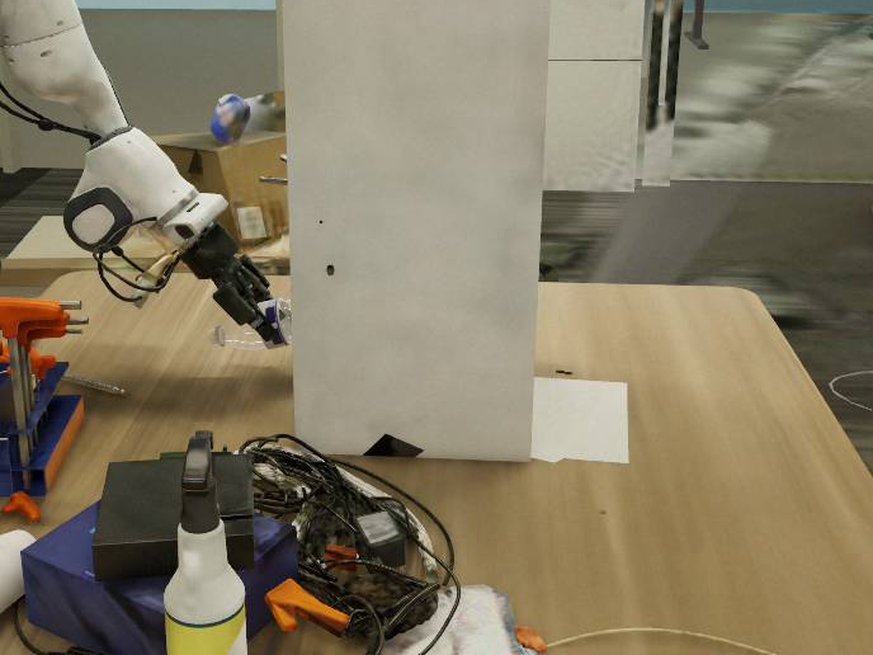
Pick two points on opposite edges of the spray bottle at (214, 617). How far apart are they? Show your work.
True span ≈ 6.7 cm
Endpoints: (165, 619), (244, 616)
Apparent span = √((244 - 165)² + (619 - 616)²) = 79 px
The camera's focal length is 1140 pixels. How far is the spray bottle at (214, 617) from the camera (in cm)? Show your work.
Depth = focal length × true span / apparent span = 1140 × 6.7 / 79 = 96.7 cm
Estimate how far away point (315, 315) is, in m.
1.369
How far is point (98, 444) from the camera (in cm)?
145.4
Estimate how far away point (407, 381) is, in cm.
138.7
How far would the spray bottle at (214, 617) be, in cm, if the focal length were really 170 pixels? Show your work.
Depth = focal length × true span / apparent span = 170 × 6.7 / 79 = 14.4 cm
